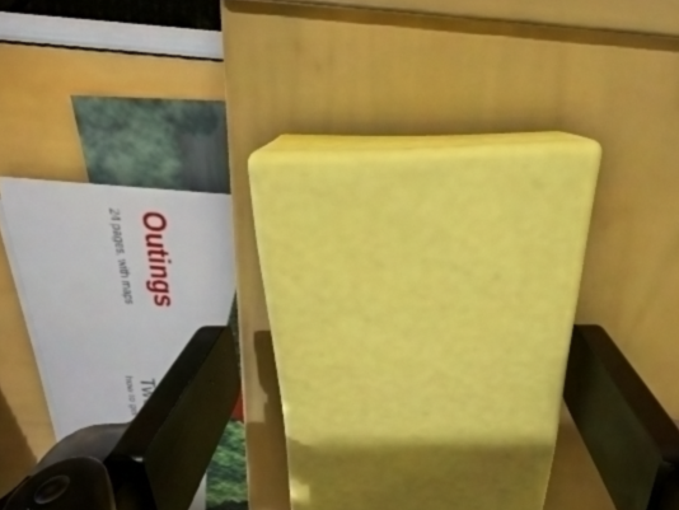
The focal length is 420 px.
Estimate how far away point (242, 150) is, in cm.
10.1
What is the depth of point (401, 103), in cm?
9.7
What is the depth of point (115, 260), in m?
0.14
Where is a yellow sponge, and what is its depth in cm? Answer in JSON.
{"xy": [424, 308], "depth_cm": 8.8}
